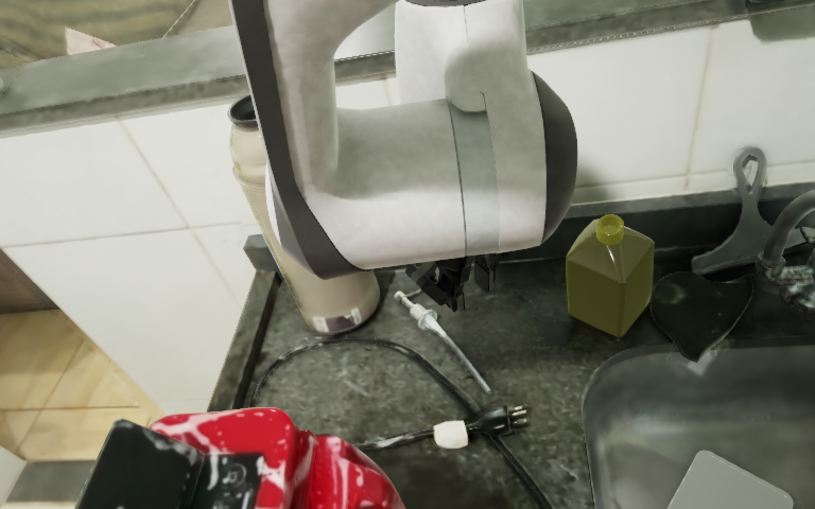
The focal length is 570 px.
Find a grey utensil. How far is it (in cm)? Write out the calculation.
Pixel: (749, 231)
Opposite edges: (720, 271), (767, 164)
Apparent size = sqrt((767 - 720)^2 + (271 - 164)^2) = 117 px
True size ≈ 12.8 cm
Depth = focal length * true size / apparent size = 570 * 12.8 / 117 = 62.4 cm
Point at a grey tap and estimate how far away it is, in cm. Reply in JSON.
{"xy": [780, 275], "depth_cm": 58.4}
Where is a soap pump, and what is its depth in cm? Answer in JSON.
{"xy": [423, 321], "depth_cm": 68.1}
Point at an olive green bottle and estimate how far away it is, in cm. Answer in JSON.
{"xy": [597, 292], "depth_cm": 60.1}
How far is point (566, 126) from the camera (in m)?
0.318
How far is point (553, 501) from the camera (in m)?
0.526
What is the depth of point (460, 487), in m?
0.553
